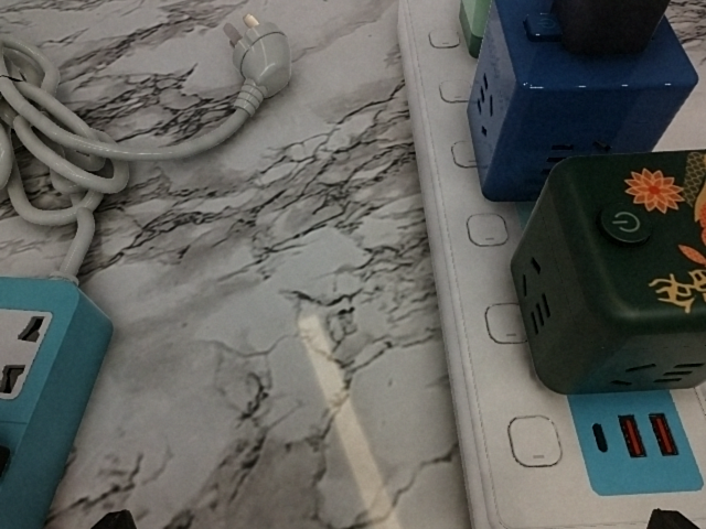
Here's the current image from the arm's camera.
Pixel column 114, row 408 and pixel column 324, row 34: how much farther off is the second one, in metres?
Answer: roughly 0.123 meters
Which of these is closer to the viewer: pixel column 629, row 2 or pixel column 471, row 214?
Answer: pixel column 629, row 2
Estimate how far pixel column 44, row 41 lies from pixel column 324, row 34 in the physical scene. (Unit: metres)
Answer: roughly 0.184 meters
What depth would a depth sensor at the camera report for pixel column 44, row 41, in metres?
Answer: roughly 0.341 meters
